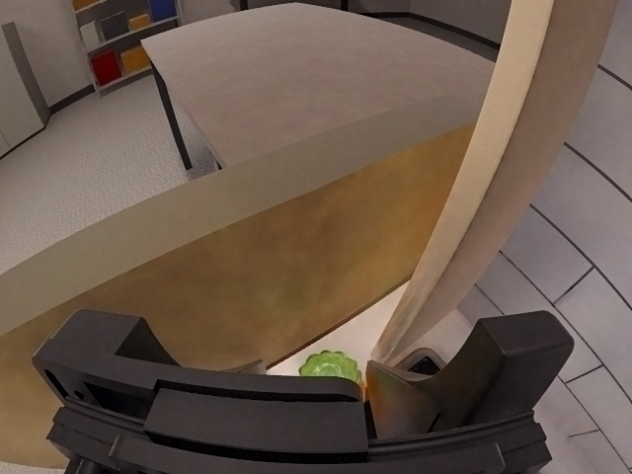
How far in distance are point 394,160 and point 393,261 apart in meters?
0.087

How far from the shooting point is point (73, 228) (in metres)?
1.175

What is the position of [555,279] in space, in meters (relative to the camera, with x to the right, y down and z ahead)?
(0.123, 0.022, 0.120)

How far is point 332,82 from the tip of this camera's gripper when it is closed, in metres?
0.435

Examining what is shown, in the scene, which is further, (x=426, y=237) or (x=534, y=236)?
(x=426, y=237)

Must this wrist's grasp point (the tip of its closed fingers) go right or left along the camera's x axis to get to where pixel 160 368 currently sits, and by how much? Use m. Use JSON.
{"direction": "left", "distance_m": 0.023}

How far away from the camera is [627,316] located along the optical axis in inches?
3.29

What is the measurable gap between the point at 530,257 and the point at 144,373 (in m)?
0.167

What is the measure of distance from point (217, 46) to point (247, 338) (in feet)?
2.484

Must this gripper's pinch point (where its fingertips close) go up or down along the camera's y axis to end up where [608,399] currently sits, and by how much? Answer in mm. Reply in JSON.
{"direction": "down", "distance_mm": 25}

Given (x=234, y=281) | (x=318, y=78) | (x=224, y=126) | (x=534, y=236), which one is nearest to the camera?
(x=234, y=281)

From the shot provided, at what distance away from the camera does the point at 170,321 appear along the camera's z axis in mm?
96

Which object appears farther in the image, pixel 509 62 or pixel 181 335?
pixel 181 335

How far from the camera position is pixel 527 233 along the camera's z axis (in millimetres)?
127

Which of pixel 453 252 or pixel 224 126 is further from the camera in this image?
pixel 224 126

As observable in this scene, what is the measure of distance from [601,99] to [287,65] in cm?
53.7

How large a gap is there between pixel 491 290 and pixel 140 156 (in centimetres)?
181.5

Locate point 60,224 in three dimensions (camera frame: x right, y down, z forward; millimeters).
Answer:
(-1342, -65, 1196)

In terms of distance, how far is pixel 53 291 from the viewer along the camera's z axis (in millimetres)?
64

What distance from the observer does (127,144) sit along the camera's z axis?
63.16 inches

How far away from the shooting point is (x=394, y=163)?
0.361 feet

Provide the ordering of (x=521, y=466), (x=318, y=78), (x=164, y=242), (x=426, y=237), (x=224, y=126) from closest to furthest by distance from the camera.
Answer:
(x=521, y=466)
(x=164, y=242)
(x=426, y=237)
(x=224, y=126)
(x=318, y=78)

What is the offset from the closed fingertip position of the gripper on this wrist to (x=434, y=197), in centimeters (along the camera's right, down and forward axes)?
(6.5, -9.1, 0.4)

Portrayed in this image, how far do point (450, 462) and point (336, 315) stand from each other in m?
0.165

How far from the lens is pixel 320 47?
578 millimetres

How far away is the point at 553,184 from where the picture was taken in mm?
104

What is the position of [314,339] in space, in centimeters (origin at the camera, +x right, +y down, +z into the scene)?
(-0.1, 6.9, 19.8)
